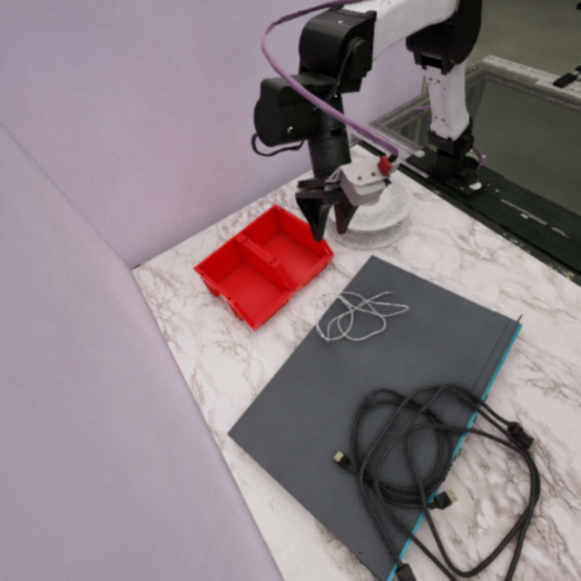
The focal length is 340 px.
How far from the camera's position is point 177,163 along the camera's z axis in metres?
0.771

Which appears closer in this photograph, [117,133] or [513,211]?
[117,133]

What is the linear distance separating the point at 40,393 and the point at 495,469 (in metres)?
0.581

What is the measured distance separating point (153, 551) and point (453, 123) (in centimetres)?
81.2

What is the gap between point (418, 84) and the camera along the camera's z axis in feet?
3.522

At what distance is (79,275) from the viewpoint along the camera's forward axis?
0.446 meters

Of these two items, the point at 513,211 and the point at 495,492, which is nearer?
the point at 495,492

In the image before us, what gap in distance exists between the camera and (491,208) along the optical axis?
78.2cm

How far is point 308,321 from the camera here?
690mm

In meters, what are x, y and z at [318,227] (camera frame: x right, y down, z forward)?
(0.044, -0.101, 0.541)

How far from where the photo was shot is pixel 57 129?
0.601 meters

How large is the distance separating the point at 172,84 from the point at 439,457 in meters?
0.800

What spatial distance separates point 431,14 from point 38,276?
58.8 centimetres

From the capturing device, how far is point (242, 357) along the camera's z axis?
2.195 ft

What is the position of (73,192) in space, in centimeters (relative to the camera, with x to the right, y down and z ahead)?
(-43.7, -19.8, 68.0)

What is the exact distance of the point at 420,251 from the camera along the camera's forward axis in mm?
744

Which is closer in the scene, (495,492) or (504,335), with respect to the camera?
(495,492)
